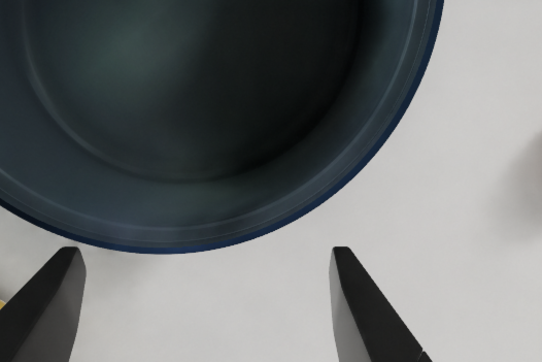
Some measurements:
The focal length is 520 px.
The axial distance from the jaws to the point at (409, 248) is 8.6 cm.
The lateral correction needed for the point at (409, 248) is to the right.
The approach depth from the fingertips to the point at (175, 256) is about 8.4 cm.
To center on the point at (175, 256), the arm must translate left.
